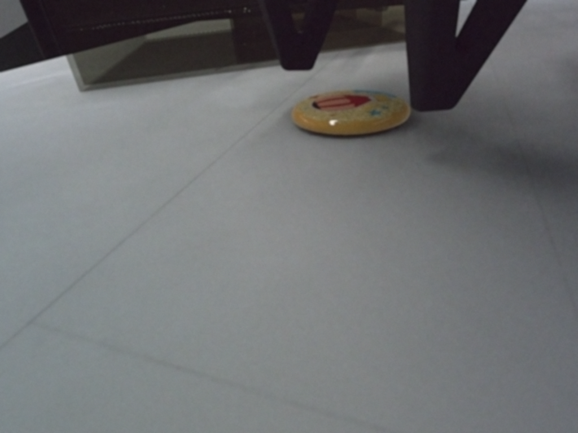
(1) is pixel [317, 96] behind the round yellow badge at [369, 109] depth-wise
(yes/no)
Solution: Yes.
(2) What distance is pixel [469, 79] from the camera at? In m, please.
Solution: 0.100
(3) Is pixel [276, 22] less than 0.2 metres away from where the picture was taken? (yes/no)
Solution: Yes.
(4) Is the distance from the camera to pixel [463, 62] smaller than the distance from the camera to pixel [394, 104]? (yes/no)
Solution: Yes.
(5) I want to know how far pixel [350, 96] is from the camera. In m, please.
Solution: 0.145
(6) Estimate depth: pixel [507, 25]. In m, please.
Solution: 0.094
(7) I need the actual distance from the round yellow badge at [369, 109] to pixel [469, 79], not the on-screen one. In m, please.
Solution: 0.037
